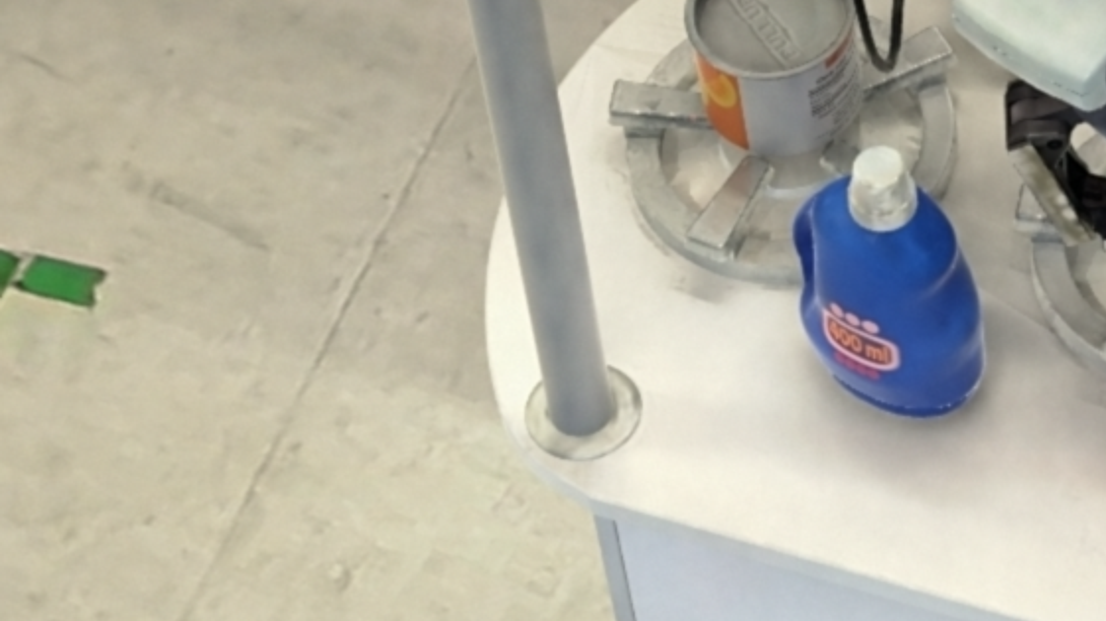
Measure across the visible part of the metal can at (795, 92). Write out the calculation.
Actual size ≈ 6.3 cm
Edge pixels: (704, 109), (863, 80)
Size in the image = √((863 − 704)² + (109 − 80)²) = 162 px
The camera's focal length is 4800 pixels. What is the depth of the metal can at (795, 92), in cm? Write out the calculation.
Distance from the camera = focal length × actual size ÷ size in the image = 4800 × 6.3 ÷ 162 = 186.7 cm
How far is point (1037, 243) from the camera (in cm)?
184.5
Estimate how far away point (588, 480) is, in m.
1.814
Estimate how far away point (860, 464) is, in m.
1.807
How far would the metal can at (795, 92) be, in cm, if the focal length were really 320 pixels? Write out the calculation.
Distance from the camera = focal length × actual size ÷ size in the image = 320 × 6.3 ÷ 162 = 12.4 cm
